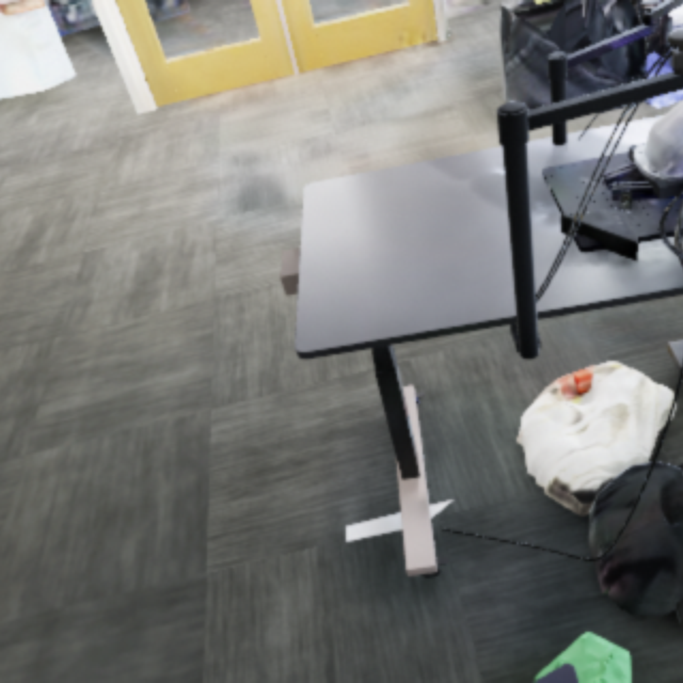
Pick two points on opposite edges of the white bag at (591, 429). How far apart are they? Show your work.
Physical span ≈ 41.1 cm
Edge pixels: (536, 479), (648, 379)
Span in pixels = sqrt((648 - 536)^2 + (479 - 379)^2) = 150 px
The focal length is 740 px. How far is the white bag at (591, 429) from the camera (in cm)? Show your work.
Distance = focal length * physical span / span in pixels = 740 * 41.1 / 150 = 202.8 cm
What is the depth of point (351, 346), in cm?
123.9
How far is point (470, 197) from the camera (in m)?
1.522
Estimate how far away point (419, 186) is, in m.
1.594
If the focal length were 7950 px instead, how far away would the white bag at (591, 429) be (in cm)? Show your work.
Distance = focal length * physical span / span in pixels = 7950 * 41.1 / 150 = 2178.3 cm
